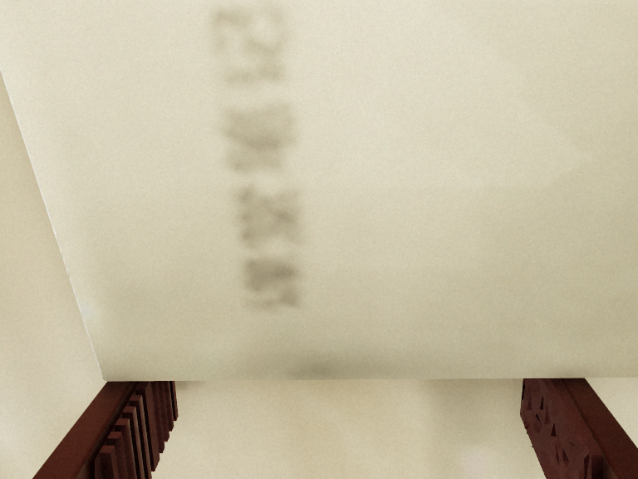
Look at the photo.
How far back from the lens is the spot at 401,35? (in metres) 0.093
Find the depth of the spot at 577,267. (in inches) 4.5
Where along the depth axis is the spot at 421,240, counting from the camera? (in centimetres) 11.3
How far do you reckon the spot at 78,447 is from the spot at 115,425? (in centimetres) 0.9
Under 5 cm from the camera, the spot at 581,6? no
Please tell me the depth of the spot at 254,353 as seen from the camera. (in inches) 5.1
